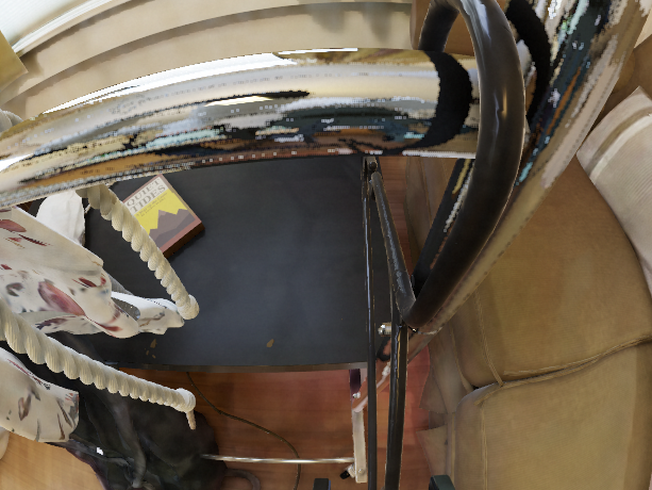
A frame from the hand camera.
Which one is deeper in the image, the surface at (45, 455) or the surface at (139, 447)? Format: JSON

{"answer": "surface at (45, 455)"}

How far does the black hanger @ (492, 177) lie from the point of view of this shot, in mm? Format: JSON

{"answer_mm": 41}

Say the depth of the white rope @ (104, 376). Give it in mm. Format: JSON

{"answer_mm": 124}

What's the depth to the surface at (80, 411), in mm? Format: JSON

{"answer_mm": 405}

